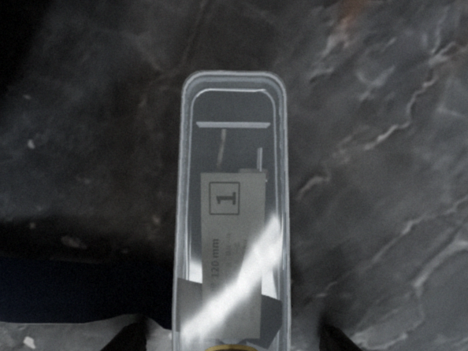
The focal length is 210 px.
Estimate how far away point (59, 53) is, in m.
0.07
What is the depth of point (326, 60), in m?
0.07
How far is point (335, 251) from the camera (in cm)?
8.7
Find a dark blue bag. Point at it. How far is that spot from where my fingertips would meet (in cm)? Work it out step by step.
Where the fingertips would meet: at (233, 339), depth: about 8.7 cm
Dark blue bag: at (48, 281), depth: about 7.1 cm
Forward = object depth - fingertip depth = 7.1 - 8.7 = -1.6 cm
Right of the fingertips: about -6.1 cm
Down from the fingertips: about -3.0 cm
Total distance = sqrt(forward^2 + right^2 + down^2) = sqrt((-1.6)^2 + (-6.1)^2 + (-3.0)^2) = 7.0 cm
